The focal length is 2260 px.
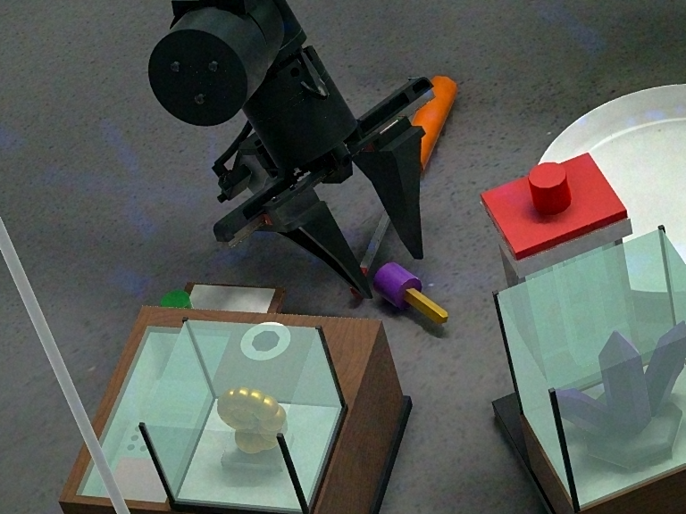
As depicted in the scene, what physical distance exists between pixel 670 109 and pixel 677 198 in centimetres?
8.0

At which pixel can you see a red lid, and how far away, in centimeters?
(571, 207), 120.4 centimeters

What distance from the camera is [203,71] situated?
4.248 ft

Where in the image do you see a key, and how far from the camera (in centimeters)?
(392, 276), 141.8 centimeters

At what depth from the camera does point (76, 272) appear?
4.965ft

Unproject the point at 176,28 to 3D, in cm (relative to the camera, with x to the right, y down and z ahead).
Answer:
(-9.5, -13.1, 129.5)

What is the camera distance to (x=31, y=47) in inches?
66.85

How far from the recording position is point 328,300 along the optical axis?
144.7 centimetres

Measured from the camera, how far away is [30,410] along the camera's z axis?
1.43 metres

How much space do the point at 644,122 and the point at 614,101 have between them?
25 millimetres

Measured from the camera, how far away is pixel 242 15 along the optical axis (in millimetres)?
1313

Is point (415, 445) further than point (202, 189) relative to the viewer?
No

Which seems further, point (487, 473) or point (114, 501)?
point (487, 473)

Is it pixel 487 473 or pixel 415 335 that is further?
pixel 415 335

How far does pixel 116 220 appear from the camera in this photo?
5.058ft

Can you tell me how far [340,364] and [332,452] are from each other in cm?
6.7

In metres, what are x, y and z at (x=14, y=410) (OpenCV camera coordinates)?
(-0.208, 0.098, 1.435)

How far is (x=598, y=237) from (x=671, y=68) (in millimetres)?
366

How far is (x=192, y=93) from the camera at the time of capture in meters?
1.30
